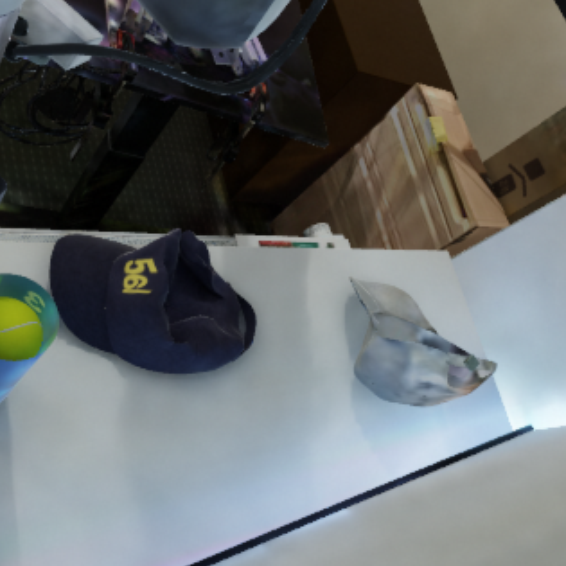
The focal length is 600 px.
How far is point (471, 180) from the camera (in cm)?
146.1
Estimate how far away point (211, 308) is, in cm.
82.1
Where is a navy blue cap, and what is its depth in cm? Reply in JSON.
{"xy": [150, 308], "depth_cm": 70.2}
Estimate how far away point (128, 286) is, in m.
0.72
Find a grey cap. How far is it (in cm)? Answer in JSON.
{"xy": [415, 372], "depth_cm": 84.8}
